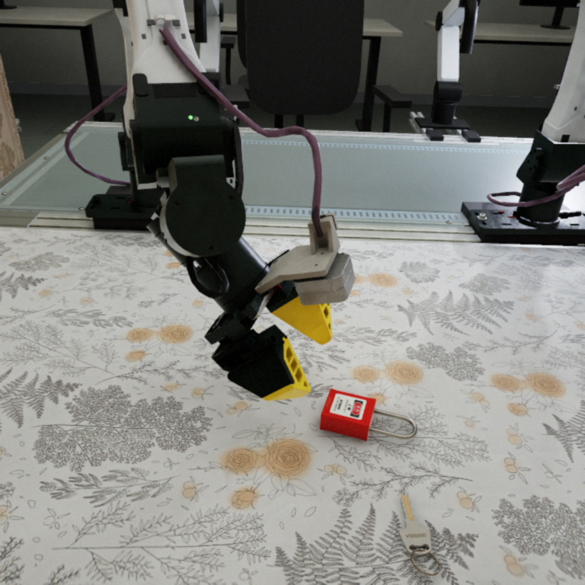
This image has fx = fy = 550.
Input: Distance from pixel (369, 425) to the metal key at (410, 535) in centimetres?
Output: Close to 10.2 cm.
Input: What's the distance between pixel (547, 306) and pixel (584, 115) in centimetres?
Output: The distance is about 26.8 cm.
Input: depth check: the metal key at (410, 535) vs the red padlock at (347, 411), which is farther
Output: Looks like the red padlock.
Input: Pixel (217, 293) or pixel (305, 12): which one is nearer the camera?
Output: The closer one is pixel (217, 293).
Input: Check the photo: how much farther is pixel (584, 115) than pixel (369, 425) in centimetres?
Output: 24.8 cm.
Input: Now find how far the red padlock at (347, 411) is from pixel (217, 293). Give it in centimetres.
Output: Around 17.5 cm, point to point.
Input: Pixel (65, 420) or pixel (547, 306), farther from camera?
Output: Looks like pixel (547, 306).
